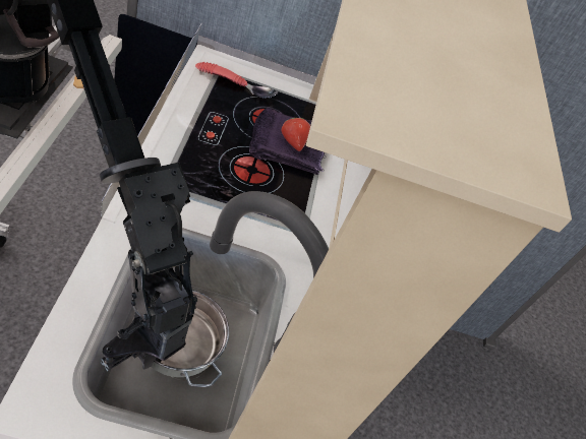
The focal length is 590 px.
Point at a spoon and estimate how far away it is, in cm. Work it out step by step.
Pixel: (237, 79)
Endpoints: (197, 63), (273, 96)
Apparent size = sqrt((273 - 197)**2 + (96 - 63)**2) = 83 px
Actual size ~ 12.8 cm
Distance from the camera = focal length * actual size / apparent size = 590 * 12.8 / 83 = 91.0 cm
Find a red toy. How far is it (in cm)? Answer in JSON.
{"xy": [296, 132], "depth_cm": 83.3}
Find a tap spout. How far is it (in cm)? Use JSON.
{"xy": [316, 247], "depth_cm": 53.4}
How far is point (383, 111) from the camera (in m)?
0.252
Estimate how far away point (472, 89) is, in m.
0.286
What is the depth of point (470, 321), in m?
1.538
